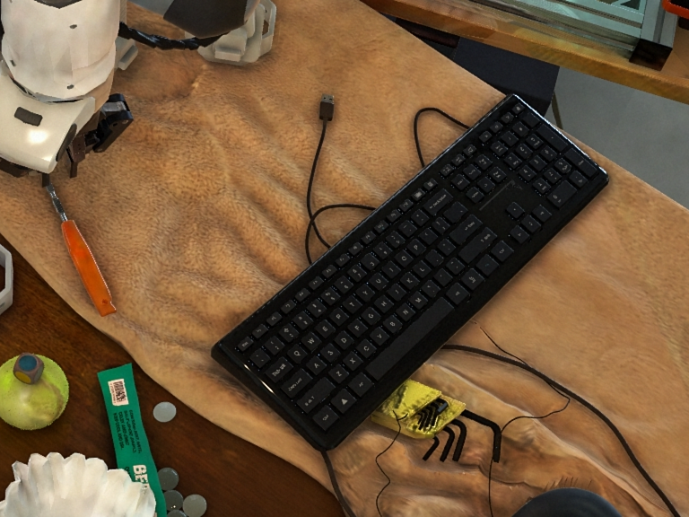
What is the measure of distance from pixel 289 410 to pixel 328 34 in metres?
0.459

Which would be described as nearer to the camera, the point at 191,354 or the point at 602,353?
the point at 191,354

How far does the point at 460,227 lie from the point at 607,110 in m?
1.273

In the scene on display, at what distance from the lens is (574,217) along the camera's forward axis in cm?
133.8

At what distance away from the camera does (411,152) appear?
1355mm

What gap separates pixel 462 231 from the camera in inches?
50.60

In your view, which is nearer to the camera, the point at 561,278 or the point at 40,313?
the point at 40,313

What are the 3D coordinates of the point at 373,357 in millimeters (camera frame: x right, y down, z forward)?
(26, 89, 1194)

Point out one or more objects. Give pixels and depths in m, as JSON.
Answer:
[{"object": "black keyboard", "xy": [397, 276], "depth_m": 1.244}, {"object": "yellow green tennis ball", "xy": [31, 414], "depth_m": 1.098}, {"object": "orange handled spatula", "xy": [90, 282], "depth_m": 1.203}, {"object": "black cord", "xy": [614, 430], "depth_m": 1.206}, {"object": "usb cable", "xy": [327, 107], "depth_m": 1.357}]

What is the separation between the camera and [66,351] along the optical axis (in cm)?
118.4

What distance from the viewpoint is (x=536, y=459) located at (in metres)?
1.182

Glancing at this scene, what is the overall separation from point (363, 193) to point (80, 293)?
295 millimetres

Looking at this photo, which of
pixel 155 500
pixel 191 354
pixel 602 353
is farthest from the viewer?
pixel 602 353

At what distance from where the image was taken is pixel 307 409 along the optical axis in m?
1.147

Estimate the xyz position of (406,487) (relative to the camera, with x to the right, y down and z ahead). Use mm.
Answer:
(54, 198, 1153)

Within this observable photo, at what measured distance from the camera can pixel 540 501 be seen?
1127mm

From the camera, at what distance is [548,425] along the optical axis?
1.217 m

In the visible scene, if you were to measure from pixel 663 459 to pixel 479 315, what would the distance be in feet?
0.693
